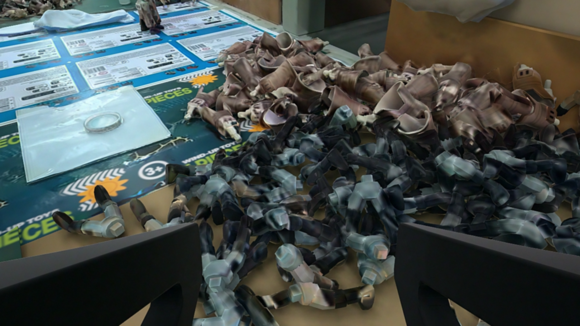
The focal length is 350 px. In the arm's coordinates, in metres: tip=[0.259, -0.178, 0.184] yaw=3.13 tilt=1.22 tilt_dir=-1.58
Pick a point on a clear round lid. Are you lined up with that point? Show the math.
Clear round lid: pixel (108, 117)
Where the gripper would land, going straight down: below the picture
Offset right in the picture ≈ -0.185 m
Offset up in the picture ≈ 0.252 m
Picture right, in the arm's axes = (cos(yaw), sin(yaw)) = (cos(3.13), sin(3.13)) = (-1.000, 0.012)
Picture up, in the arm's axes = (-sin(yaw), cos(yaw)) = (-0.012, -1.000)
Move = offset right × picture right + offset up × picture up = -0.185 × (-1.000, 0.012) + 0.252 × (-0.012, -1.000) = (0.182, -0.254) m
Goal = tip + move = (0.259, -0.178) + (0.182, -0.254) = (0.441, -0.432) m
Length of the move = √(0.182² + (-0.254)²) = 0.312 m
Lined up (within 0.02 m)? 0.312 ≥ 0.02, so no
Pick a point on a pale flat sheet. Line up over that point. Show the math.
Pale flat sheet: pixel (53, 141)
Where the gripper would land, going straight down: below the picture
Offset right in the picture ≈ -0.221 m
Offset up in the picture ≈ 0.213 m
Picture right, in the arm's axes = (cos(yaw), sin(yaw)) = (cos(3.13), sin(3.13)) = (-1.000, 0.012)
Picture up, in the arm's axes = (-sin(yaw), cos(yaw)) = (-0.012, -1.000)
Move = offset right × picture right + offset up × picture up = -0.221 × (-1.000, 0.012) + 0.213 × (-0.012, -1.000) = (0.218, -0.216) m
Goal = tip + move = (0.259, -0.178) + (0.218, -0.216) = (0.477, -0.394) m
Length of the move = √(0.218² + (-0.216)²) = 0.307 m
Lined up before moving (within 0.02 m)? 0.307 ≥ 0.02, so no
